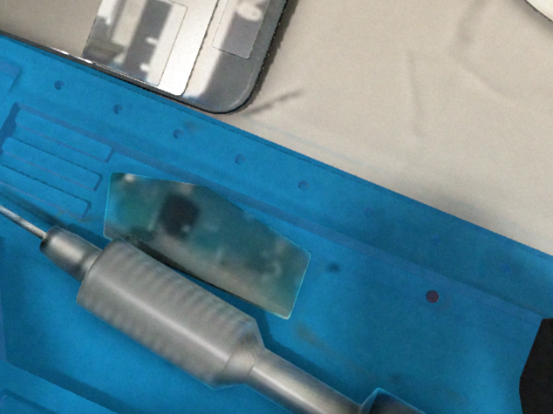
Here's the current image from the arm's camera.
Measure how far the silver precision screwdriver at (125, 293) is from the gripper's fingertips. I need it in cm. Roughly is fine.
roughly 8 centimeters

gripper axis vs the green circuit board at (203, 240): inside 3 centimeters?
no

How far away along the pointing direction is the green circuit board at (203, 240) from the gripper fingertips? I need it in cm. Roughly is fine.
roughly 7 centimeters

